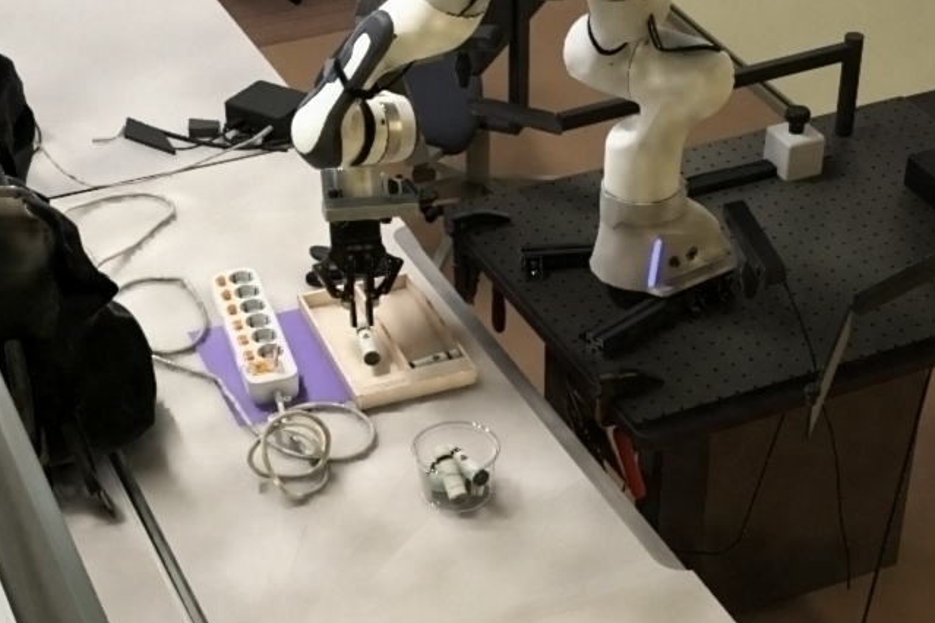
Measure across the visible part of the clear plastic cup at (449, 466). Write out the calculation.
Physical size ≈ 10.2 cm
Edge pixels: (417, 466), (494, 466)
Size in the image = 494 - 417 = 77 px
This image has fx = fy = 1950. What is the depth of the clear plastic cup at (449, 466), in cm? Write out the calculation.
Depth = focal length × physical size / size in the image = 1950 × 10.2 / 77 = 258.3 cm
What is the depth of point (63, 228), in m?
2.541
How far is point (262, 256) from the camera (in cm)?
312.5
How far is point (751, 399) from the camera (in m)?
2.779
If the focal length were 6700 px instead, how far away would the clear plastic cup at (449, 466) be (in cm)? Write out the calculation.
Depth = focal length × physical size / size in the image = 6700 × 10.2 / 77 = 887.5 cm
